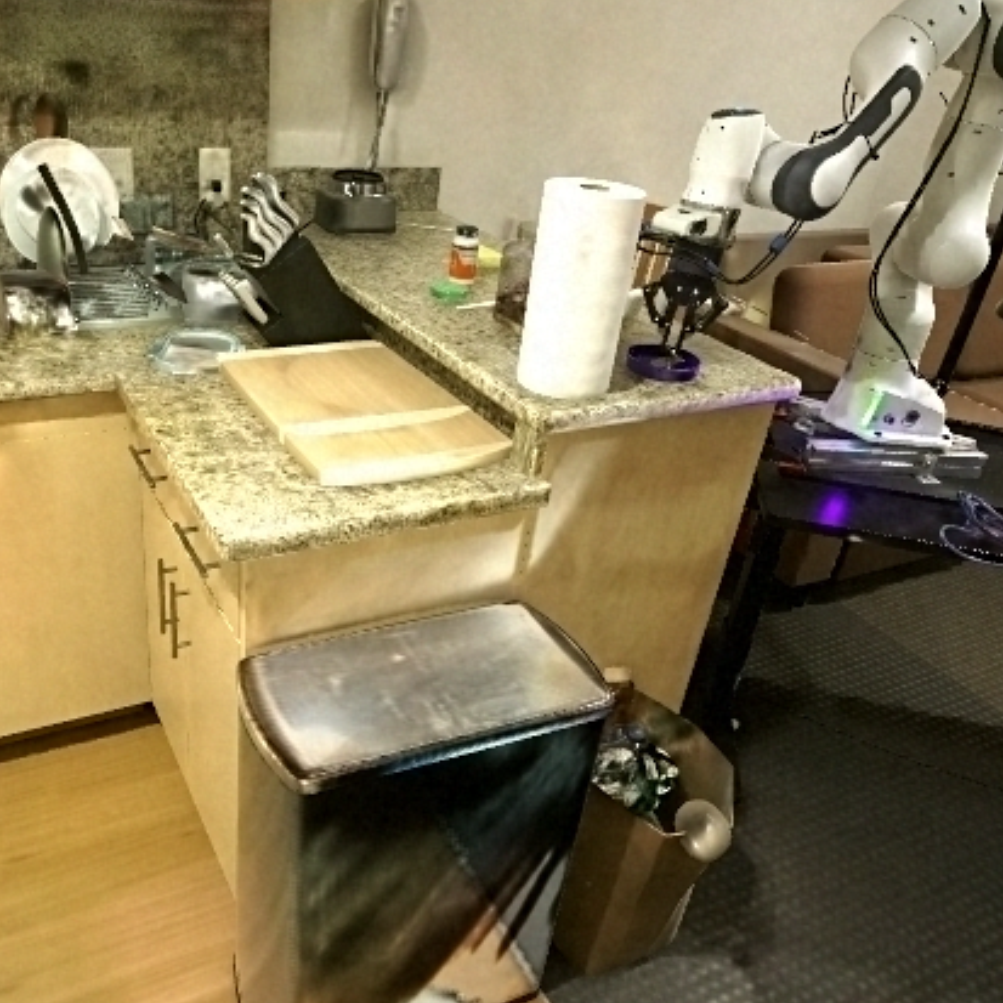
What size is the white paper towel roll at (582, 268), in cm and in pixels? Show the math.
Physical size ≈ 29.8 cm
Edges: (561, 397), (597, 179)
Size in the image = √((597 − 561)² + (397 − 179)²) = 221 px
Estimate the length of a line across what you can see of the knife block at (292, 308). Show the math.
Physical size ≈ 16.5 cm
Edges: (257, 330), (336, 281)
Size in the image = √((336 − 257)² + (330 − 281)²) = 93 px
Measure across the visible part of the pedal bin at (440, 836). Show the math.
Physical size ≈ 49.5 cm
Edges: (238, 844), (572, 847)
Size in the image = √((572 − 238)² + (847 − 844)²) = 334 px
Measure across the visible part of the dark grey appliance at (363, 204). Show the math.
Physical size ≈ 18.2 cm
Edges: (315, 204), (397, 204)
Size in the image = 397 − 315 = 82 px
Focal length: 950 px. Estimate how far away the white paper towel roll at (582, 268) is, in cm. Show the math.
Distance = focal length × physical size ÷ size in the image = 950 × 29.8 ÷ 221 = 128.1 cm
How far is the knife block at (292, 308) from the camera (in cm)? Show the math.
Distance = focal length × physical size ÷ size in the image = 950 × 16.5 ÷ 93 = 168.5 cm
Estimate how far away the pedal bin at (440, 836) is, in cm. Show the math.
Distance = focal length × physical size ÷ size in the image = 950 × 49.5 ÷ 334 = 140.8 cm
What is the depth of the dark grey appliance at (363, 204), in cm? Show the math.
Distance = focal length × physical size ÷ size in the image = 950 × 18.2 ÷ 82 = 210.9 cm
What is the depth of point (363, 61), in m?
2.173
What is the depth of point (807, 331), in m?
2.674
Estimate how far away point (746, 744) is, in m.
2.200
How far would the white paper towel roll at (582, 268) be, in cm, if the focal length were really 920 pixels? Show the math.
Distance = focal length × physical size ÷ size in the image = 920 × 29.8 ÷ 221 = 124.1 cm
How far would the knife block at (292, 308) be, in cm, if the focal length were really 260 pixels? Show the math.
Distance = focal length × physical size ÷ size in the image = 260 × 16.5 ÷ 93 = 46.1 cm
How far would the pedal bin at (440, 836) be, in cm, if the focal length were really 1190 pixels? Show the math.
Distance = focal length × physical size ÷ size in the image = 1190 × 49.5 ÷ 334 = 176.4 cm
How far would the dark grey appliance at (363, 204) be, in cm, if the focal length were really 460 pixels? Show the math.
Distance = focal length × physical size ÷ size in the image = 460 × 18.2 ÷ 82 = 102.1 cm
